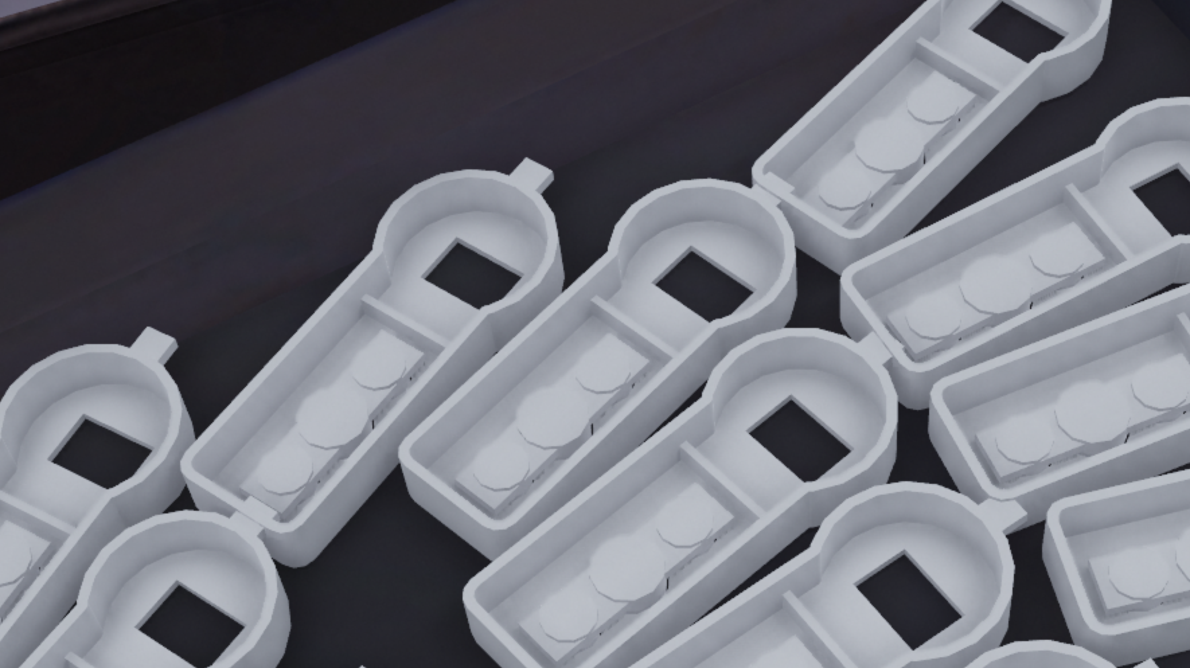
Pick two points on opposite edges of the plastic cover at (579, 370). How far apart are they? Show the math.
True span ≈ 5.6 cm
Endpoints: (418, 504), (781, 205)
Span in the image = √((781 − 418)² + (504 − 205)²) = 470 px
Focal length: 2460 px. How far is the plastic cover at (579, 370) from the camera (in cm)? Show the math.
Distance = focal length × true span / span in the image = 2460 × 5.6 / 470 = 29.3 cm
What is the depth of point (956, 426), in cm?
27.0
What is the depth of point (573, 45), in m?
0.297
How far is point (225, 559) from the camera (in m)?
0.275
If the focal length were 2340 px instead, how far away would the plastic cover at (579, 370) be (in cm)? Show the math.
Distance = focal length × true span / span in the image = 2340 × 5.6 / 470 = 27.9 cm
